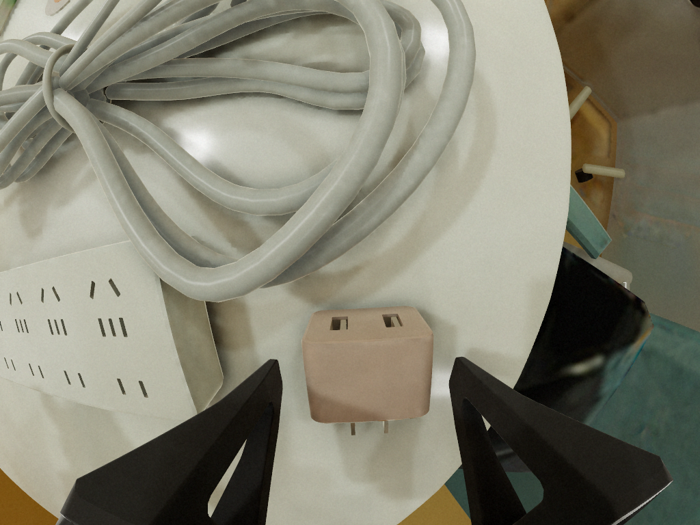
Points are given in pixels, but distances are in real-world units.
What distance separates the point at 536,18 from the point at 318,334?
17.8cm

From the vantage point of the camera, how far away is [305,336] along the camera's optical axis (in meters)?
0.09

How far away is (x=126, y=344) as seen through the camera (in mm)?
85

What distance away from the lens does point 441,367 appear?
11.9 cm

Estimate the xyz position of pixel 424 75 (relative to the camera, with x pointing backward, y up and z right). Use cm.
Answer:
(-10.2, 7.5, 3.0)

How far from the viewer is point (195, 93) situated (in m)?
0.10

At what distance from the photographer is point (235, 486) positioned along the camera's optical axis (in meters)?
0.07

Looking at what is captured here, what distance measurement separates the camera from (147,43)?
0.08 meters

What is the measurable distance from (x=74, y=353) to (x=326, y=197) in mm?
127

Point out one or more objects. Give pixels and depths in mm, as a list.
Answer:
- grey cable coil (97, 77): 74 mm
- pink charger plug (342, 380): 84 mm

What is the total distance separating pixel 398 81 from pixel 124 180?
0.08 meters

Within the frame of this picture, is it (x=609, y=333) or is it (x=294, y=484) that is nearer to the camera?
(x=294, y=484)

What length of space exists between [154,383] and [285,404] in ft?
0.19

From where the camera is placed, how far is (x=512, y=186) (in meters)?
0.11

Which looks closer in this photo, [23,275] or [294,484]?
[23,275]

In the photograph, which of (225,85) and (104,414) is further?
(104,414)

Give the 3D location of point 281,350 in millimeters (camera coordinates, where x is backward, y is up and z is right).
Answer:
(-118, -36, -28)

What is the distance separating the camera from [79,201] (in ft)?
0.35
